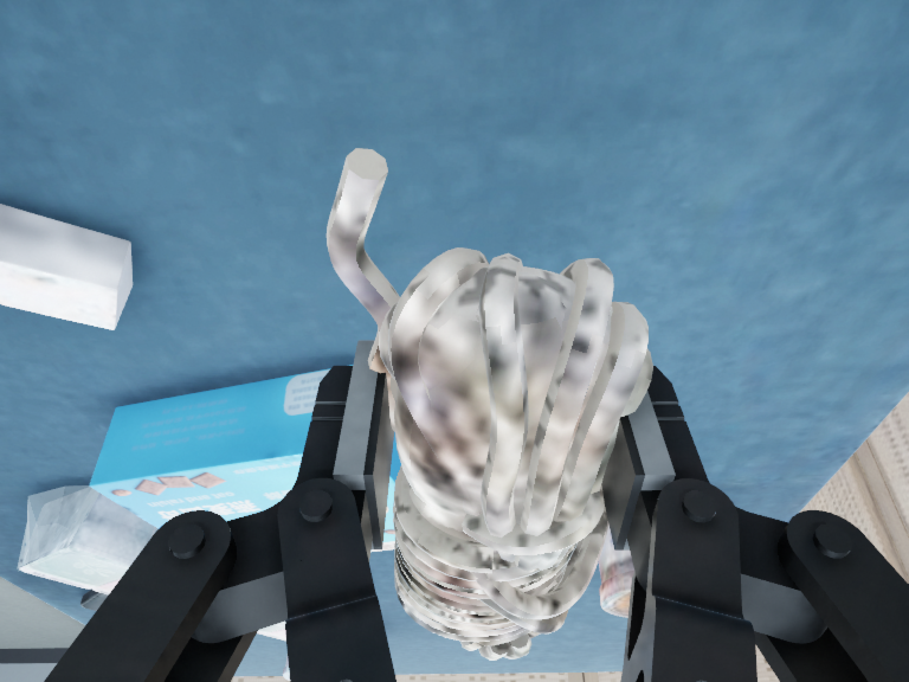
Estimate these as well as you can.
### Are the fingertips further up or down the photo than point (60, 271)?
down

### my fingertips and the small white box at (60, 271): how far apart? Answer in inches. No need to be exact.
8 inches

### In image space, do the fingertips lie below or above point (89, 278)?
below

